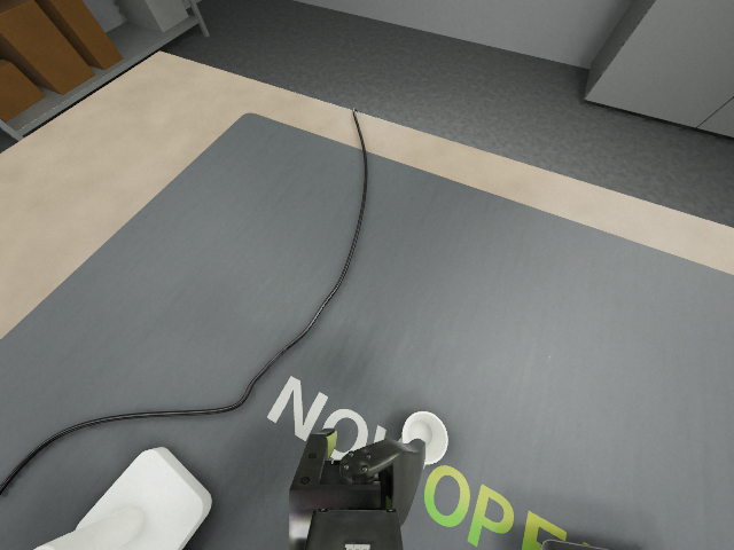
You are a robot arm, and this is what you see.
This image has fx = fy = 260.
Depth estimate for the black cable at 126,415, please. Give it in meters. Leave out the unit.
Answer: 0.236
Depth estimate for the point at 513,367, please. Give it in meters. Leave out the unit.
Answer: 0.258
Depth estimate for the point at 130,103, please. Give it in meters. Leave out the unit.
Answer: 0.441
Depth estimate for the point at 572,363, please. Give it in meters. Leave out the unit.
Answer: 0.260
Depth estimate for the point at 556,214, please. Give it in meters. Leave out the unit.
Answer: 0.342
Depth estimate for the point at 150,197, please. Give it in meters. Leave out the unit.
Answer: 0.353
